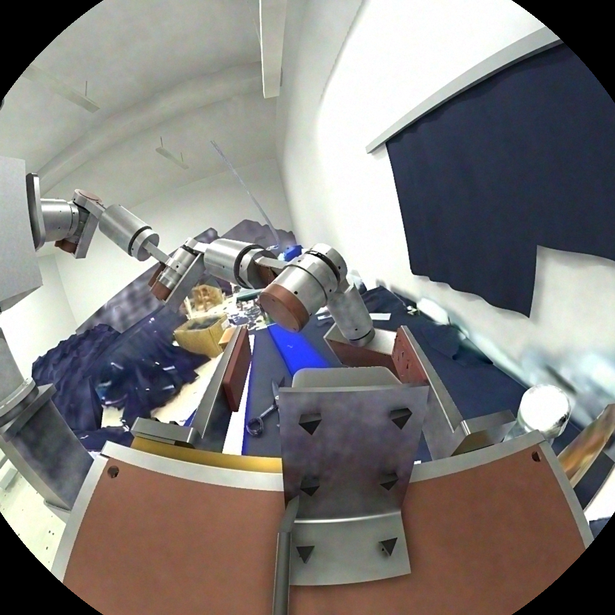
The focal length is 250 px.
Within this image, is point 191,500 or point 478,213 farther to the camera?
point 478,213

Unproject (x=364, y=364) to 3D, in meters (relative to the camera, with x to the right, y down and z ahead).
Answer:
(0.098, 0.098, 0.424)

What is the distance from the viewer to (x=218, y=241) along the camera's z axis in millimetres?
420

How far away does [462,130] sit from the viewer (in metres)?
0.38

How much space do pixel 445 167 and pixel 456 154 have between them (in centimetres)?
5.4

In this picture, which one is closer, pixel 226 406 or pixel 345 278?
pixel 226 406

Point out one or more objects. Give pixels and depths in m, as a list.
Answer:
- black scissors [258,432]: 0.518 m
- dark cloth [382,298]: 1.075 m

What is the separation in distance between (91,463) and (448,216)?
0.95 metres

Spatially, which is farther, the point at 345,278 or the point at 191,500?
the point at 345,278

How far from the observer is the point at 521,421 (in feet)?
0.76

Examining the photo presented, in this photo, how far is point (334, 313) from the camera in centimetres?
35.7

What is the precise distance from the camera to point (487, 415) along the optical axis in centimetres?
7.1

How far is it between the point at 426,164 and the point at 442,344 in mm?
507

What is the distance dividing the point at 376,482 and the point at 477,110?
0.61m

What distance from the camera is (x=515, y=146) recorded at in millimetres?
275

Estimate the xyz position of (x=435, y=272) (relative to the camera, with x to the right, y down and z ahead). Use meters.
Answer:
(0.382, -0.103, 0.691)

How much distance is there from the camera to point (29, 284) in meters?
0.24

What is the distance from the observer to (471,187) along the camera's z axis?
1.432 feet
